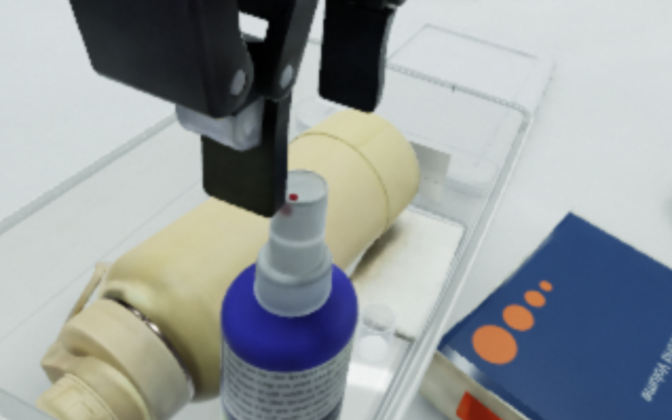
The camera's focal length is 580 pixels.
depth of the surface at (241, 140) (meters)	0.131
farther target (the surface at (347, 292), the surface at (383, 169))	surface at (383, 169)
the surface at (108, 28) depth (meters)	0.103
Euclidean the surface at (347, 292)–the surface at (225, 231) (meters)	0.113
the surface at (225, 231) observed depth (meters)	0.324
